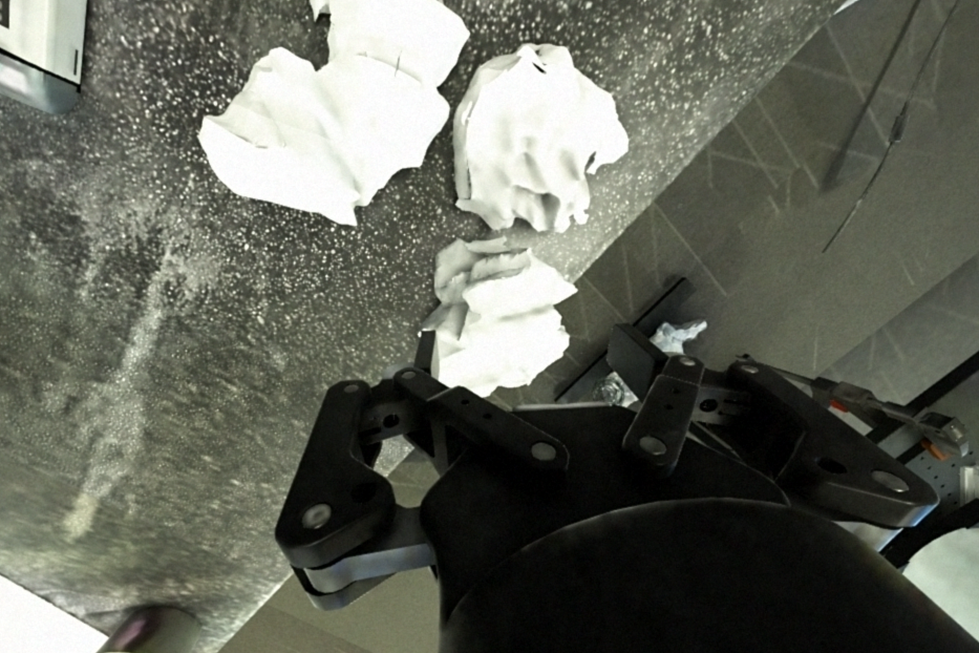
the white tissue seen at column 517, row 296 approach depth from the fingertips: 5 cm
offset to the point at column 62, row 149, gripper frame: 31 cm to the left / 9 cm up / 14 cm forward
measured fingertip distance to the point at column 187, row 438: 35 cm
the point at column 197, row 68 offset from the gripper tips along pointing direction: 15 cm
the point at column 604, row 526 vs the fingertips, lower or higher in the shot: lower
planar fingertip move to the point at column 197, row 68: 21 cm to the left / 13 cm up
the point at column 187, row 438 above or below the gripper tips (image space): below
